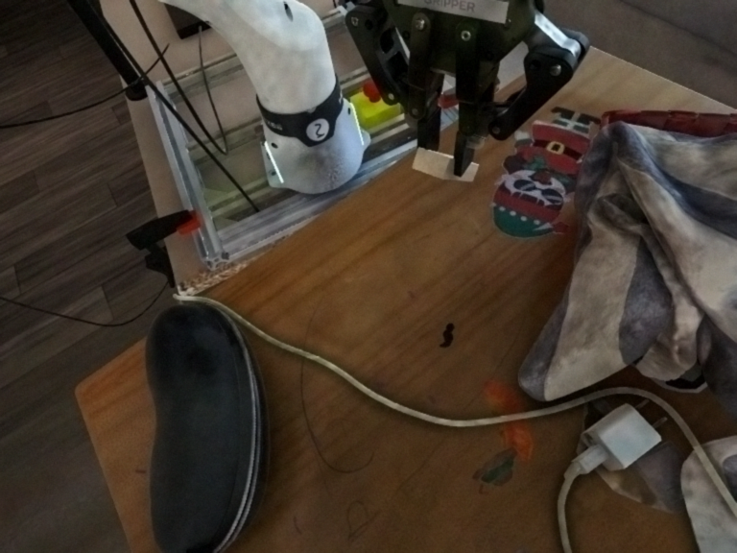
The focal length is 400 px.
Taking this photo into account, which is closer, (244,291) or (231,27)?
(244,291)

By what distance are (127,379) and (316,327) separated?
157 millimetres

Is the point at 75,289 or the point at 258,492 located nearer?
the point at 258,492

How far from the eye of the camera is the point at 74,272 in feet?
5.281

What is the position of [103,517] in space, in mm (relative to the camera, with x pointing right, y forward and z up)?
(-758, 1146, -689)

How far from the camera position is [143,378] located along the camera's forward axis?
31.9cm

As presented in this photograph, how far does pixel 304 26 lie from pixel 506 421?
462 mm

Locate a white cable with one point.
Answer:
(728, 500)

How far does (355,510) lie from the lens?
10.03 inches

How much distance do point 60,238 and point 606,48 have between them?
7.150ft

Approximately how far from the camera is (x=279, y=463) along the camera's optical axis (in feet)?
0.901

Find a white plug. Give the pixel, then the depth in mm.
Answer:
(589, 454), 234 mm

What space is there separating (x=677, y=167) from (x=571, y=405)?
0.153m

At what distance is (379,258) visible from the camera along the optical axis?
1.129 feet

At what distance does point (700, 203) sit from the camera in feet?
0.666

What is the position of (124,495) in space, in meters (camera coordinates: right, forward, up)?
(-0.169, 0.278, -0.152)

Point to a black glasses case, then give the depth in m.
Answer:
(221, 441), 0.223 m

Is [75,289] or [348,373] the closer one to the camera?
[348,373]

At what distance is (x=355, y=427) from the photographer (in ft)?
0.916

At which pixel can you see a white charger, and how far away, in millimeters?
(620, 441), 231 millimeters

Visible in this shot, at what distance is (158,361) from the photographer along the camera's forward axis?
25.3 centimetres
